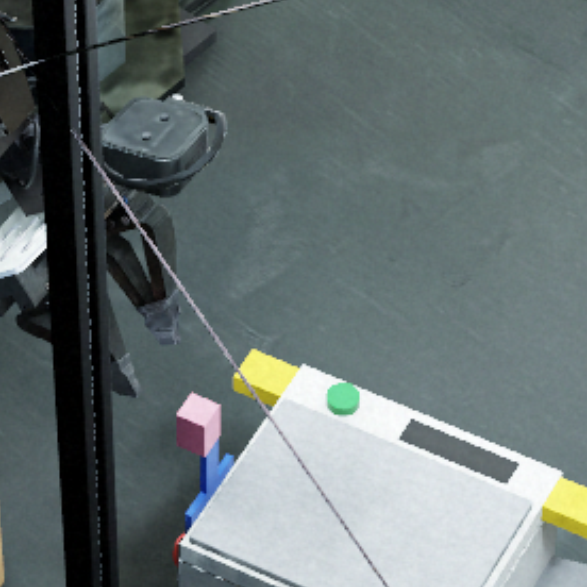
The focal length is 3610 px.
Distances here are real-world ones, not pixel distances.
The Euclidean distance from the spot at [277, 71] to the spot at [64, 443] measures 0.75 metres.
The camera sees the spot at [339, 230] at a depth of 2.37 metres.
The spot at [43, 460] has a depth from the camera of 2.24 metres.
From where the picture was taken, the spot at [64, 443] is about 1.75 metres away.
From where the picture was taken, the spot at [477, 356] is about 2.30 metres away.
